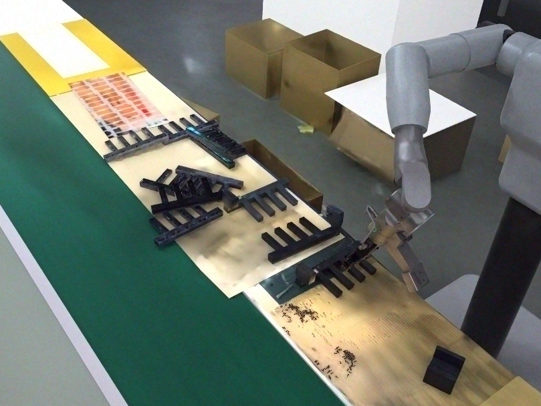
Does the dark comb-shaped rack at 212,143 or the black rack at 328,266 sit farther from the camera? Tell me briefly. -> The dark comb-shaped rack sits farther back.
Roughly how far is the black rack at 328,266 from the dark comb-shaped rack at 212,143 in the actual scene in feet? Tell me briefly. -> About 2.0 ft.
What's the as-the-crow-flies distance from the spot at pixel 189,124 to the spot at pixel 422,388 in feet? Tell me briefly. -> I'd say 3.7 ft.
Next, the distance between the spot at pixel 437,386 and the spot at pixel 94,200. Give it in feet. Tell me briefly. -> Somewhere around 3.3 ft.
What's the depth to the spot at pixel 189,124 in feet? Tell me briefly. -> I'd estimate 6.6 ft.
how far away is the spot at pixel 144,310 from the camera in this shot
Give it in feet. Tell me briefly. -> About 4.6 ft.
